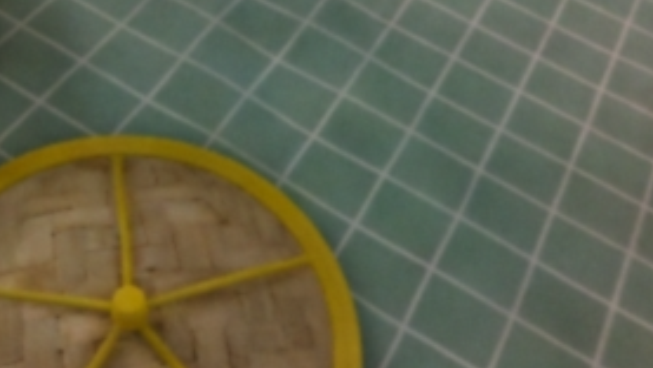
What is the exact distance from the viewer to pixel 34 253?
302 millimetres

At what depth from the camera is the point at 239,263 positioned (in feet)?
1.075

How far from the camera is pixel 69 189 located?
0.331 metres

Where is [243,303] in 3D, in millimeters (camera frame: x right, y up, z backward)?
(-39, -55, -316)

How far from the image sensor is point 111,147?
0.355 metres

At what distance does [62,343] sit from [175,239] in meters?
0.071

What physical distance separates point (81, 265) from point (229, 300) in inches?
2.74

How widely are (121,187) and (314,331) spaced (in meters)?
0.118

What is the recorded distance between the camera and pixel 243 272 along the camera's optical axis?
320 mm

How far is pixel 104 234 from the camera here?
0.313 metres

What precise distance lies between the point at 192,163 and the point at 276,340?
106 mm

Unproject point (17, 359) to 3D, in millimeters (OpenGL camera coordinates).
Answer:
(-129, -74, -274)

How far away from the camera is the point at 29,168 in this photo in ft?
1.099

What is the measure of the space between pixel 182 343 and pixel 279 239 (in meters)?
0.079

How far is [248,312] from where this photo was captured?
0.315 meters

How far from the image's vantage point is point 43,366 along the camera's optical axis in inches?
10.79

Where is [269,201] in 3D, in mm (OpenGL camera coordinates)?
(-30, -9, -361)
